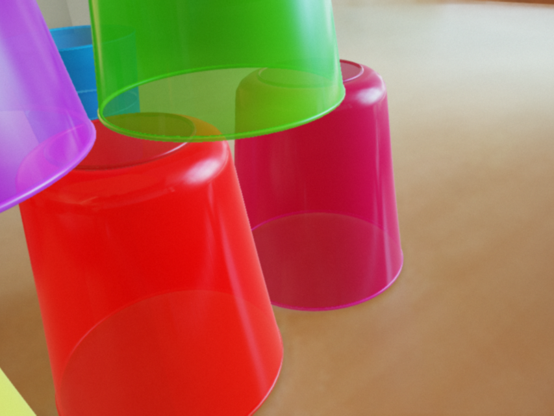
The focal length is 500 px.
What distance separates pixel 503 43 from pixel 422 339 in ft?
1.695

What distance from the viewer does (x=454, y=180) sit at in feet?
0.936

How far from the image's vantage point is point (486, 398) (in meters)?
0.155

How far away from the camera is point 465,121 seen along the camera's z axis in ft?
1.205

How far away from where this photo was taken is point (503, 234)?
23.4 centimetres

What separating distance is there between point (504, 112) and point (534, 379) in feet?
0.890

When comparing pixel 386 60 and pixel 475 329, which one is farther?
pixel 386 60

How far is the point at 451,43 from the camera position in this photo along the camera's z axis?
60.0 centimetres

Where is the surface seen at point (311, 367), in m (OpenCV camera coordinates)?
(0.012, 0.055, 0.171)

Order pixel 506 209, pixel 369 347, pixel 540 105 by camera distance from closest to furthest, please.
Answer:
pixel 369 347 → pixel 506 209 → pixel 540 105

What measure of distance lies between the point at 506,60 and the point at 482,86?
0.104 meters

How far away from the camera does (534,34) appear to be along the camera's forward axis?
24.18 inches

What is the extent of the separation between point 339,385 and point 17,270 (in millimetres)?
162

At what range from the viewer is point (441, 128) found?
14.08 inches

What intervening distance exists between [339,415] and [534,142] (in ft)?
0.829

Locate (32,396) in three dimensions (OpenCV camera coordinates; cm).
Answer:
(-8.2, 6.3, 16.9)

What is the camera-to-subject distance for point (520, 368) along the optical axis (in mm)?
164

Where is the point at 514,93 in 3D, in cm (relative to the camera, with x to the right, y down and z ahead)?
(20.3, -9.8, 41.7)

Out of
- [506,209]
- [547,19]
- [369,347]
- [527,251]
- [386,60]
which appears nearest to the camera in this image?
[369,347]

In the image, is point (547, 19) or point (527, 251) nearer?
point (527, 251)

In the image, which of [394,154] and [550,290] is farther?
[394,154]

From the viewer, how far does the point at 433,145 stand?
33.2cm

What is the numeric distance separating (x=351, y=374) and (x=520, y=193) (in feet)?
0.526
